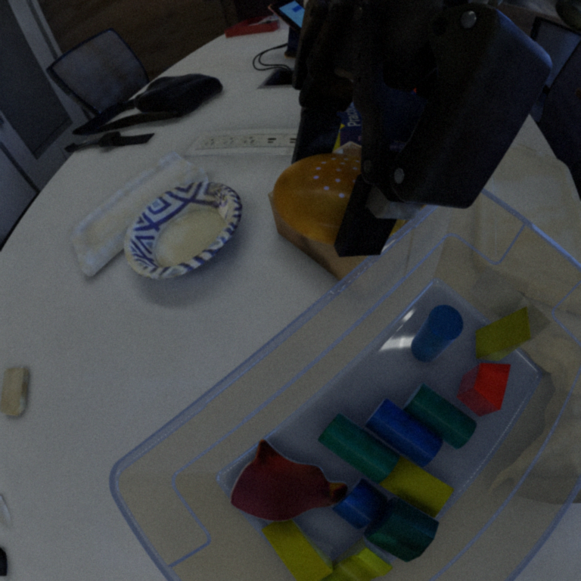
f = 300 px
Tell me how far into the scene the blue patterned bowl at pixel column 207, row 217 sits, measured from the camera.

37.4 cm.

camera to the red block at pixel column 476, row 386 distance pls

19.1 cm.

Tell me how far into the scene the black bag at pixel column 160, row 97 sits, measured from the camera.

55.5 cm.

